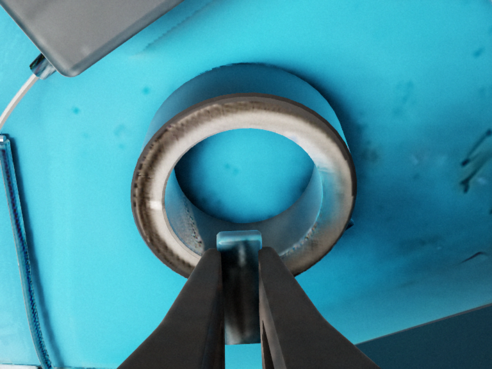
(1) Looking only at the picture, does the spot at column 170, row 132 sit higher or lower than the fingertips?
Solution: Higher
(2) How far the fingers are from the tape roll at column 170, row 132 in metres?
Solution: Around 0.033 m
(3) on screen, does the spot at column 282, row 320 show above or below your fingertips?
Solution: Below
